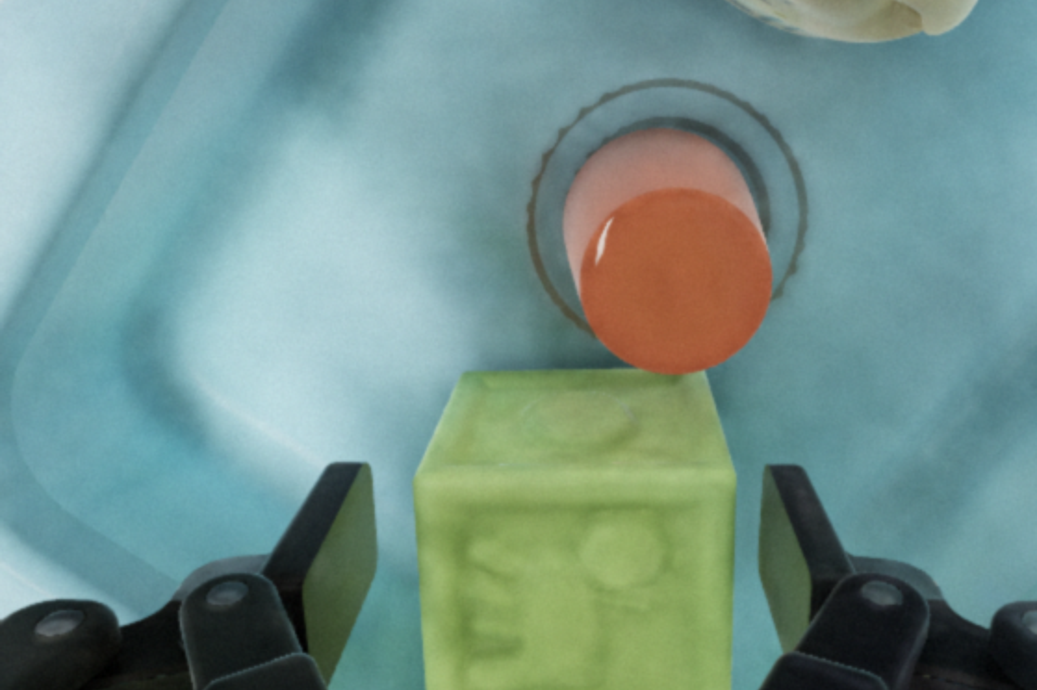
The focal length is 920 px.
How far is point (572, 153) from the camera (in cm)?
19.3
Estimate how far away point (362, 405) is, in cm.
20.6
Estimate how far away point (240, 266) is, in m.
0.197
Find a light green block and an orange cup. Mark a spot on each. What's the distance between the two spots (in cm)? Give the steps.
Light green block: pixel (538, 481), depth ~ 15.3 cm
Orange cup: pixel (665, 292), depth ~ 14.7 cm
Gap in the image plane ~ 3.7 cm
Depth gap = 15.3 - 14.7 = 0.6 cm
Total distance = sqrt(gap in the image plane**2 + depth gap**2) = sqrt(3.7**2 + 0.6**2) = 3.7 cm
